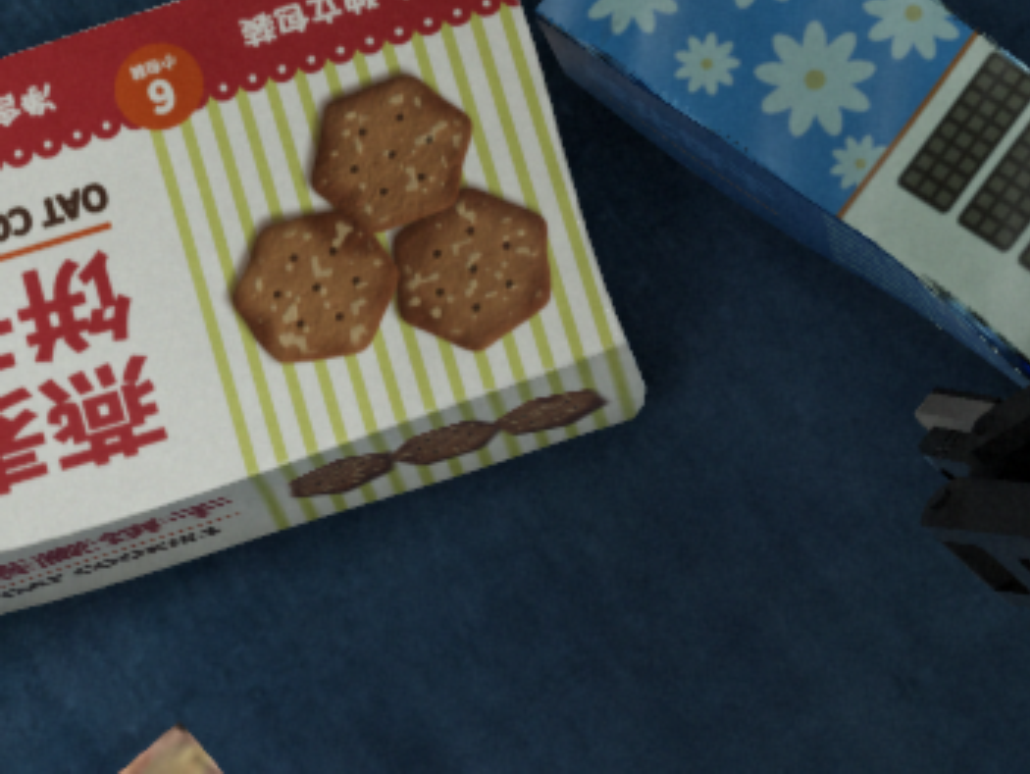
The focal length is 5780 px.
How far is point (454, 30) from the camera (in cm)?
117.3
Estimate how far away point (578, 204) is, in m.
1.159
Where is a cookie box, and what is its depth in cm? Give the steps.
Position in the image: (228, 239)
Endpoints: (166, 3), (327, 514)
Apparent size = √((327 - 166)² + (514 - 3)²) = 536 px
Real size ≈ 10.9 cm
Distance from the camera = focal length · real size / apparent size = 5780 · 10.9 / 536 = 117.5 cm
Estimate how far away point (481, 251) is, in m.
1.157
